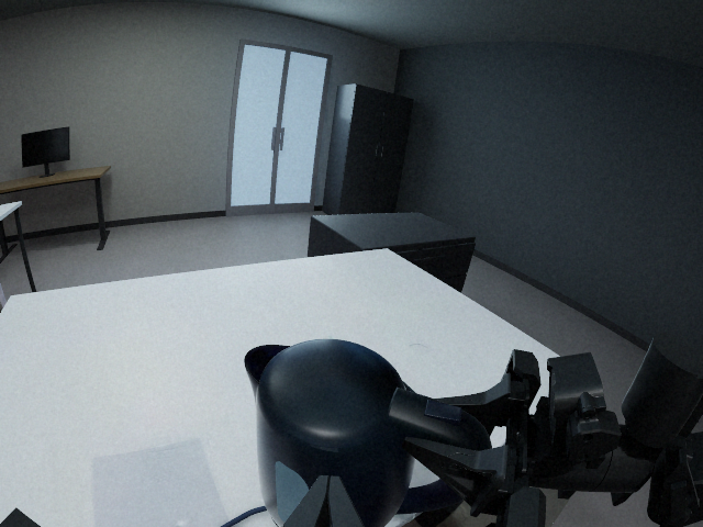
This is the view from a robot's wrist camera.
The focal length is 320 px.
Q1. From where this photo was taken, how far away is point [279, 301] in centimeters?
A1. ~73.4 centimeters

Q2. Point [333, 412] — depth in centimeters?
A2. ~19.3 centimeters

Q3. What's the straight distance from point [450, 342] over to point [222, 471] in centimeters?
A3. ~52.9 centimeters

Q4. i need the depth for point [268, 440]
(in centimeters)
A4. ~19.6 centimeters

